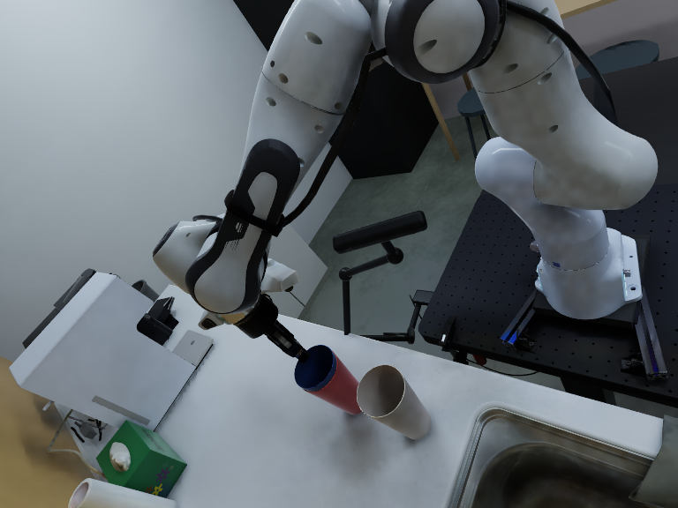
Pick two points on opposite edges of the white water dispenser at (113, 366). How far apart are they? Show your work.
Actual size ~ 40.8 cm
Endpoints: (51, 321), (169, 407)
Apparent size = sqrt((169 - 51)**2 + (407 - 321)**2) = 146 px
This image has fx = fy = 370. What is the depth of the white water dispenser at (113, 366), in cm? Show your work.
Depth = focal length * actual size / apparent size = 370 * 40.8 / 146 = 103.4 cm
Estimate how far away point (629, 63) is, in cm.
164.1
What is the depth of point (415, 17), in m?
0.335
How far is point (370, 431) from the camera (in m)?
0.755
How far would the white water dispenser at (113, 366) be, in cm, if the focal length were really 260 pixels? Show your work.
Depth = focal length * actual size / apparent size = 260 * 40.8 / 146 = 72.7 cm
